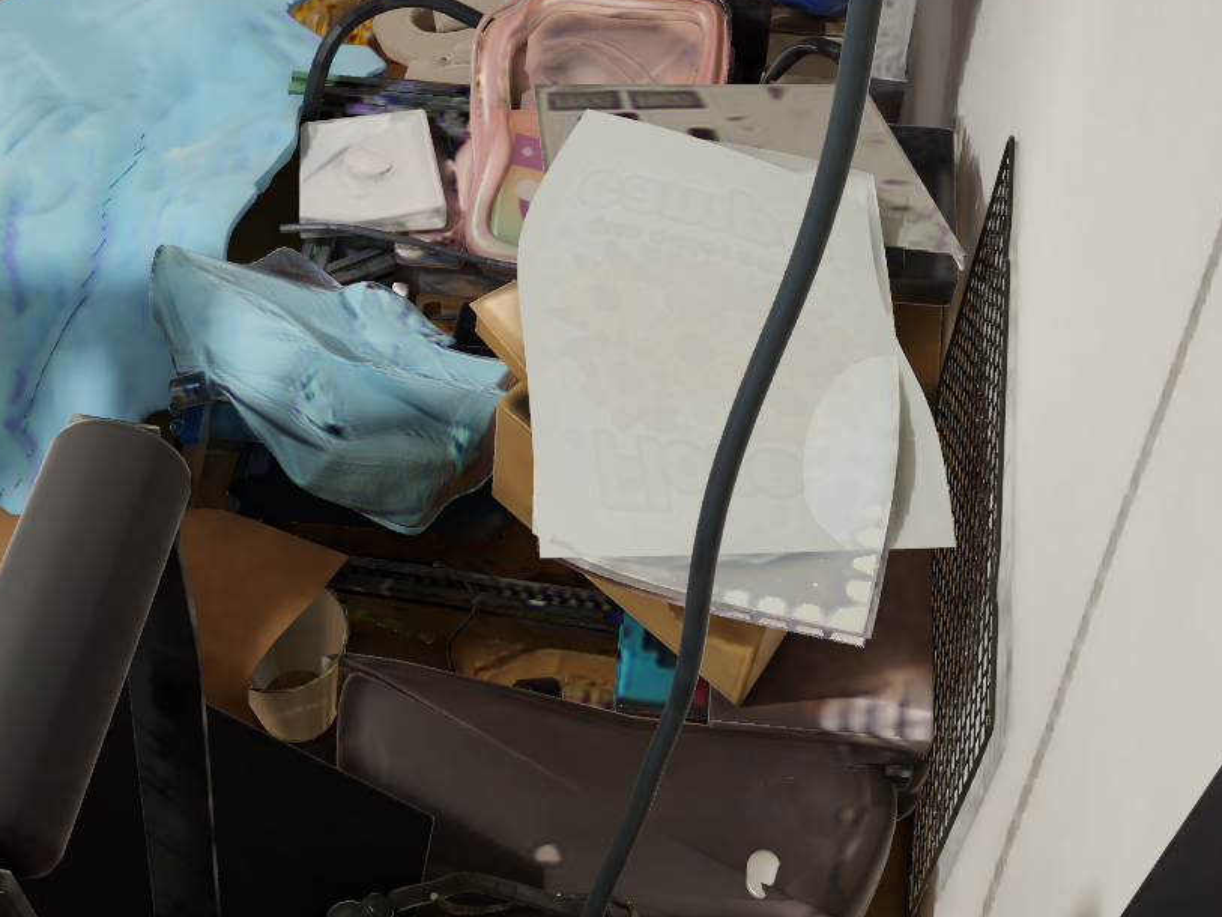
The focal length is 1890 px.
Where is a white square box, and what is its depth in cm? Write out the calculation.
Pixel: (382, 182)
Opposite edges: (300, 178), (438, 168)
Span in pixels = sqrt((438 - 300)^2 + (178 - 168)^2) = 138 px
True span ≈ 9.5 cm
Depth = focal length * true span / span in pixels = 1890 * 9.5 / 138 = 130.1 cm
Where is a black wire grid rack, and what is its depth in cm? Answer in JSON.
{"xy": [994, 632], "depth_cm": 89.8}
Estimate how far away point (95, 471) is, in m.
0.445
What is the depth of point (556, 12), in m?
1.325
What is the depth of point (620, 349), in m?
1.020
